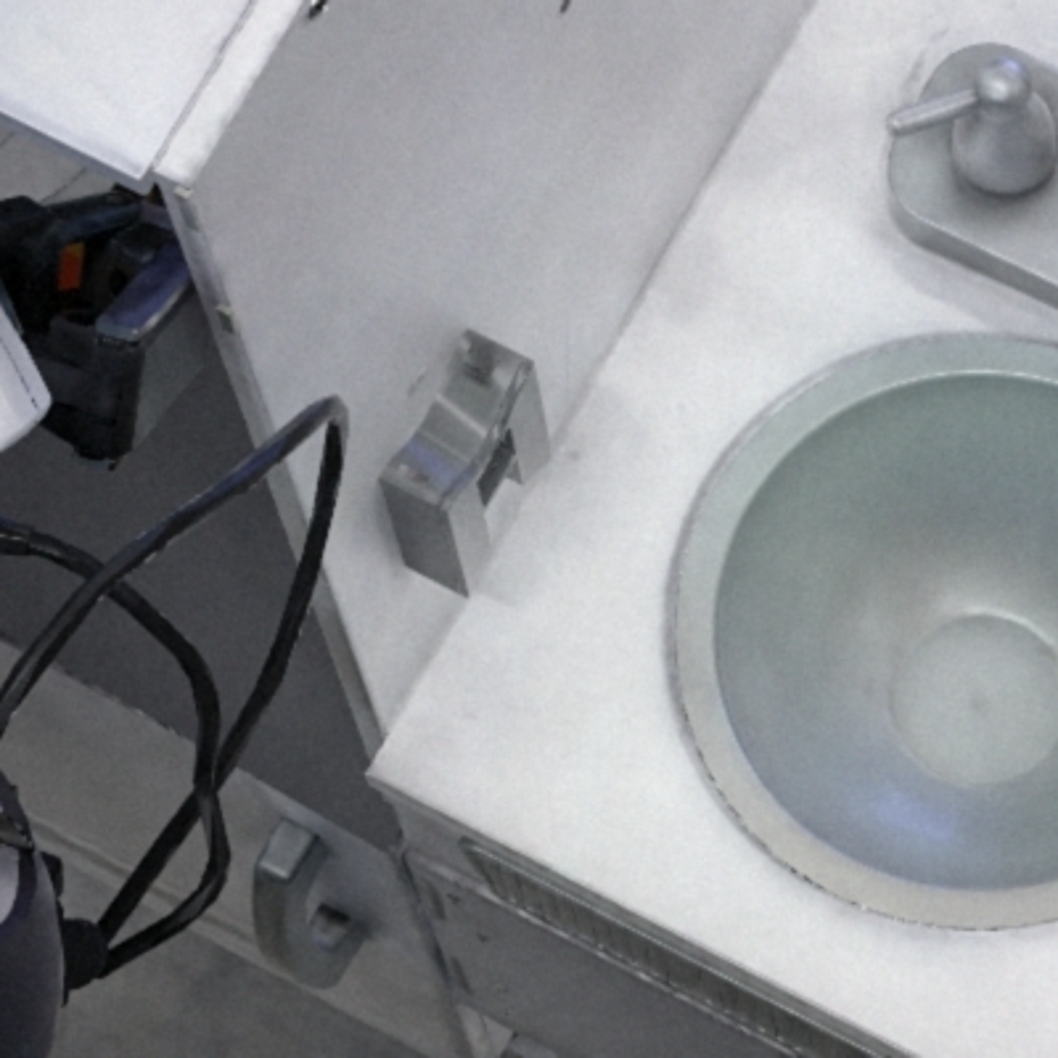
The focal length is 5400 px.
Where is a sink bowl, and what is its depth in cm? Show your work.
Pixel: (935, 665)
Edge pixels: (981, 338), (981, 930)
Apparent size = 930 - 338 = 592 px
Real size ≈ 16.5 cm
Distance from the camera = focal length × real size / apparent size = 5400 × 16.5 / 592 = 150.5 cm
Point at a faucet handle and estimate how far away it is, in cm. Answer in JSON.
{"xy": [1001, 107], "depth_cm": 142.7}
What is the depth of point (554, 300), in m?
1.402
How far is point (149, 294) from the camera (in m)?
1.132
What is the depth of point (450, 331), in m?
1.322
